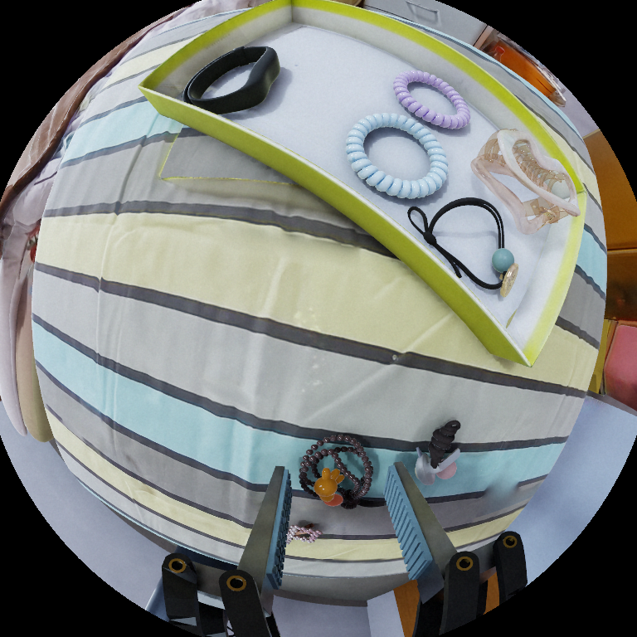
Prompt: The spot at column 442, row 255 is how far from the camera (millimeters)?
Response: Around 105 mm.

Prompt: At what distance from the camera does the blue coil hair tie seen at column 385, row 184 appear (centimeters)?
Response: Around 9.4 cm.

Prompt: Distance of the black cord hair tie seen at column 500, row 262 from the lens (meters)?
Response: Around 0.096 m.

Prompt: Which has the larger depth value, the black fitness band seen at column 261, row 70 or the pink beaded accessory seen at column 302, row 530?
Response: The pink beaded accessory.

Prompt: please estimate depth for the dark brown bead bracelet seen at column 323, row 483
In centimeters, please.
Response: Around 10.1 cm.

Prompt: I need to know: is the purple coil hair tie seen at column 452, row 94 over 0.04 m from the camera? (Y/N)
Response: Y.

